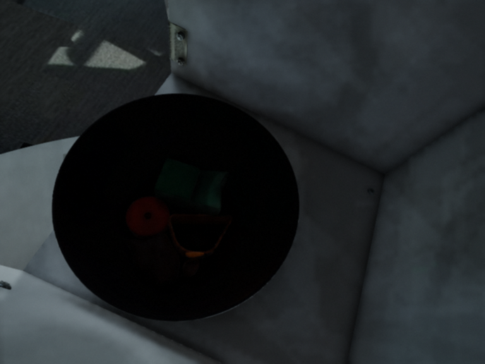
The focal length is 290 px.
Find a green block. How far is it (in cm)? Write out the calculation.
Pixel: (179, 177)
Endpoints: (169, 203), (182, 162)
Size in the image = sqrt((182 - 169)**2 + (203 - 162)**2) = 43 px
True size ~ 3.9 cm
Distance = focal length * true size / size in the image = 290 * 3.9 / 43 = 26.3 cm
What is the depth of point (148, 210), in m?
0.245
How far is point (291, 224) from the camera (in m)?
0.220
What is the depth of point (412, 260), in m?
0.225
